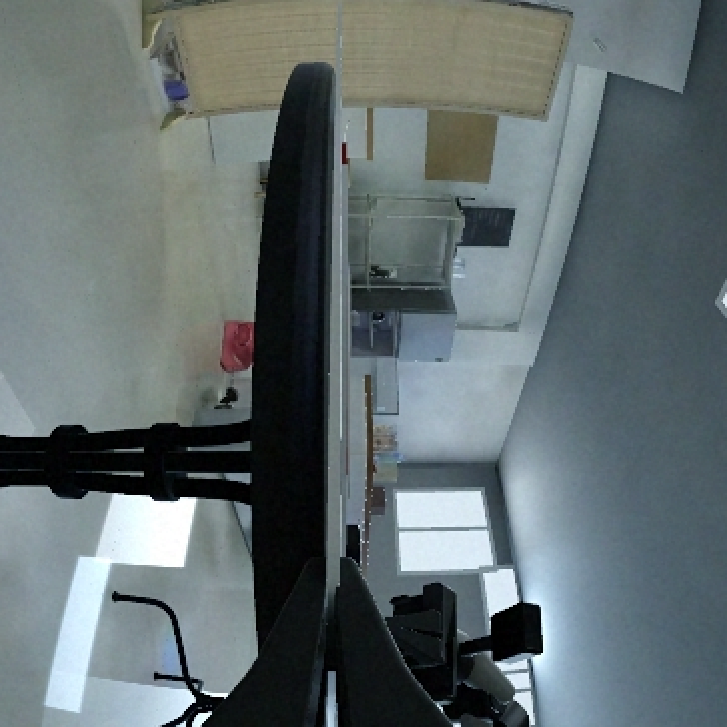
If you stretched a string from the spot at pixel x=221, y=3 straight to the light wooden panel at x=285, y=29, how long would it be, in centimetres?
The vector from the spot at pixel x=221, y=3 to the light wooden panel at x=285, y=29 has a length of 25.0 cm.
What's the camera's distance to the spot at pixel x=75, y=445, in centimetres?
The spot at pixel x=75, y=445 is at a depth of 46.9 cm.
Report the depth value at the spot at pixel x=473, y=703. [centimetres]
The spot at pixel x=473, y=703 lies at roughly 38.1 cm from the camera.
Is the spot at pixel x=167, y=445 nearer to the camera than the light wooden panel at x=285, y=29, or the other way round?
Of the light wooden panel at x=285, y=29 and the spot at pixel x=167, y=445, the lower depth value goes to the spot at pixel x=167, y=445.
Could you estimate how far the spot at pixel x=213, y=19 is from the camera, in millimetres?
The spot at pixel x=213, y=19 is at a depth of 1487 mm.
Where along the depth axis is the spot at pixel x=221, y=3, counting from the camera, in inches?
The depth of the spot at pixel x=221, y=3 is 56.4 in.
